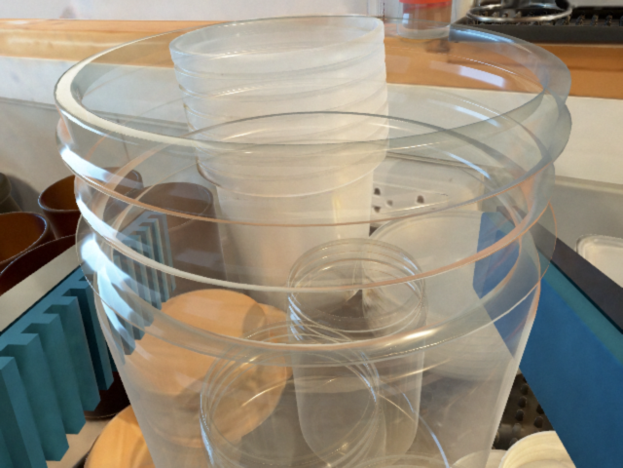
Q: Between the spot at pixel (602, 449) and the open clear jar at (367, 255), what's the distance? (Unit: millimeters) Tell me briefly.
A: Approximately 33 millimetres.
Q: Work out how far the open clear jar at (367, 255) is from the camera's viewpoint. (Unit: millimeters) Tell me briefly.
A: Its depth is about 37 millimetres.
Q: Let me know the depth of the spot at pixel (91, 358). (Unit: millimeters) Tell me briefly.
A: 63 millimetres, roughly.
